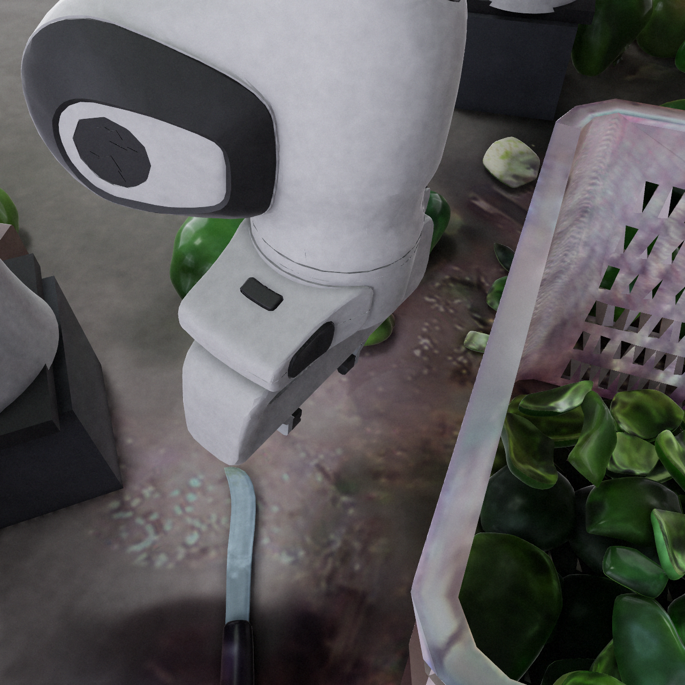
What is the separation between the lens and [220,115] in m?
0.241

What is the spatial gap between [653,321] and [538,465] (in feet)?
0.488

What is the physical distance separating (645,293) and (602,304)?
3.3 centimetres

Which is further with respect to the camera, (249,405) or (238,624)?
(238,624)

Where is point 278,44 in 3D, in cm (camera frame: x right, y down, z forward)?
(-2.3, -10.5, 23.0)

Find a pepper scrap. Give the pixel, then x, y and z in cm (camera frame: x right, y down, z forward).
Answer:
(518, 168), at (21.4, -21.2, 78.9)

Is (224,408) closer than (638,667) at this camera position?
Yes

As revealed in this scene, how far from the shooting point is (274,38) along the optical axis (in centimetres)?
22.9

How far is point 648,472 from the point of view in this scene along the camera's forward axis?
1.558 ft

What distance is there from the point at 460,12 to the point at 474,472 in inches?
6.67

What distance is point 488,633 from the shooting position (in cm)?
44.4

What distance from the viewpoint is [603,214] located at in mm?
445

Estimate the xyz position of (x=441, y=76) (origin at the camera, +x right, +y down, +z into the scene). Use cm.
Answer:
(3.7, -9.9, 24.2)

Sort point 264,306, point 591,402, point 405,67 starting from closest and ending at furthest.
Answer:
point 405,67 → point 264,306 → point 591,402

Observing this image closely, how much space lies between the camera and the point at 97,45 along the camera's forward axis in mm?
236

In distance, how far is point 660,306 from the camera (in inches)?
19.21

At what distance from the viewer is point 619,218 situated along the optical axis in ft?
1.454

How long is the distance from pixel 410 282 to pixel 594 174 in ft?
0.452

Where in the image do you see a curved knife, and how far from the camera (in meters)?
(235,649), 0.463 meters
